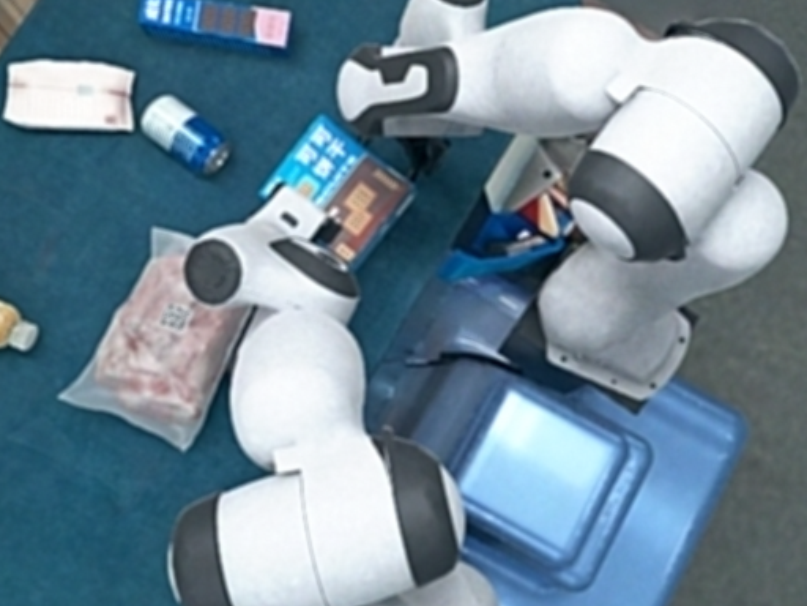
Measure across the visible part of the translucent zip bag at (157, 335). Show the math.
True span ~ 16.1 cm
Edge pixels: (115, 312), (222, 372)
Span in the image = sqrt((222 - 115)**2 + (372 - 312)**2) = 123 px
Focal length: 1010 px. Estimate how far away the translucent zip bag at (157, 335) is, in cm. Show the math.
Distance = focal length * true span / span in the image = 1010 * 16.1 / 123 = 132.2 cm
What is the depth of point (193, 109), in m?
1.47
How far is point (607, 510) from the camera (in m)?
1.46
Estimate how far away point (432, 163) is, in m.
1.33
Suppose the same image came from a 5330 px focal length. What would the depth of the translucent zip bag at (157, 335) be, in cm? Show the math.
Distance = focal length * true span / span in the image = 5330 * 16.1 / 123 = 697.7 cm
